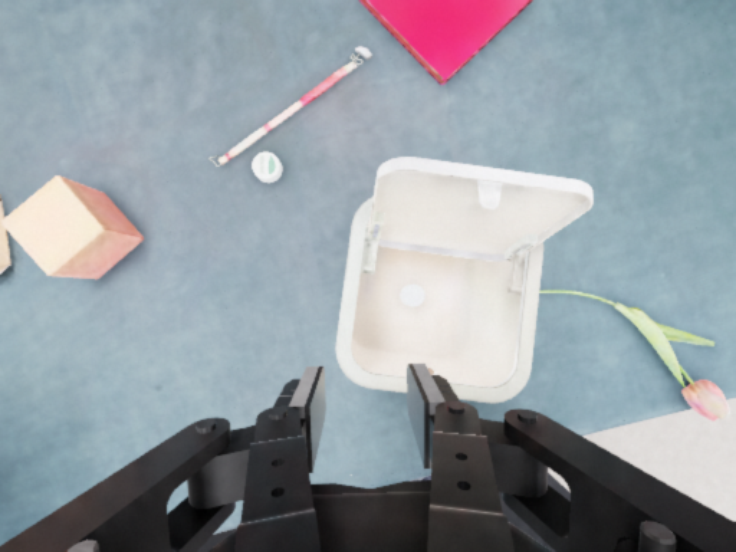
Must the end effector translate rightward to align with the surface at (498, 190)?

yes

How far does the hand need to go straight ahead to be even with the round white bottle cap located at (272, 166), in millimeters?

281 millimeters

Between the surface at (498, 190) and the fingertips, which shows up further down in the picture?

the fingertips

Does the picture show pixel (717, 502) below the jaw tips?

yes

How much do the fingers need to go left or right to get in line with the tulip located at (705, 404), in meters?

right by 0.364 meters

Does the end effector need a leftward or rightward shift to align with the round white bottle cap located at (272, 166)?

left

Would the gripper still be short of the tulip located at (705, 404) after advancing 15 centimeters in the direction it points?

yes

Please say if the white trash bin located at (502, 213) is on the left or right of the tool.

right

